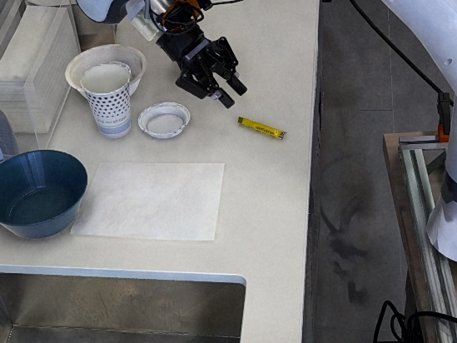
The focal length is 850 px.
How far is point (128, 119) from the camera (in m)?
1.54
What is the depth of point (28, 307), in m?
1.43
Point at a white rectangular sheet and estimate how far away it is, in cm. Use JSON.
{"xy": [185, 187], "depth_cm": 143.8}
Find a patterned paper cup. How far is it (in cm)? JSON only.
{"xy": [114, 95], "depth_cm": 146.8}
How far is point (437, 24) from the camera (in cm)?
104.1
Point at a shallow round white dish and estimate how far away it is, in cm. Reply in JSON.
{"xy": [168, 122], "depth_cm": 156.0}
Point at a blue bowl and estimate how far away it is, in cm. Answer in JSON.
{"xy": [13, 198], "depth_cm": 144.3}
